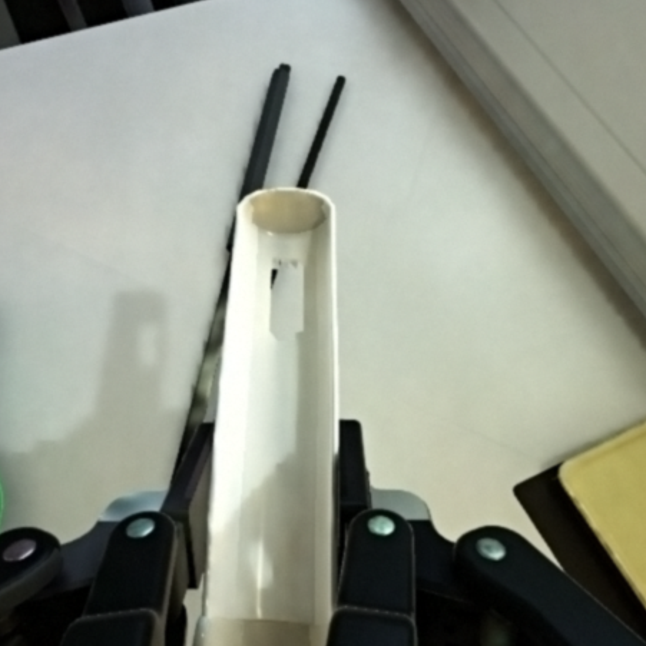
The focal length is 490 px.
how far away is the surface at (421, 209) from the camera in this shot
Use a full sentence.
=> The z-distance from the camera to the surface at (421, 209) is 35.4cm.
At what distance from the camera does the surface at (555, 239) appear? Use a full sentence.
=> The picture puts the surface at (555, 239) at a depth of 34.6cm.
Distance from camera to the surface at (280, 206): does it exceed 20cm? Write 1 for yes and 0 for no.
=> 0
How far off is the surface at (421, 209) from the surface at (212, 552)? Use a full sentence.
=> The estimated distance from the surface at (421, 209) to the surface at (212, 552) is 29.5cm.
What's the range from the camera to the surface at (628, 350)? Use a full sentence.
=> From where the picture was taken, the surface at (628, 350) is about 31.1cm away.
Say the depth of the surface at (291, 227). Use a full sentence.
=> The z-distance from the camera to the surface at (291, 227) is 14.9cm.
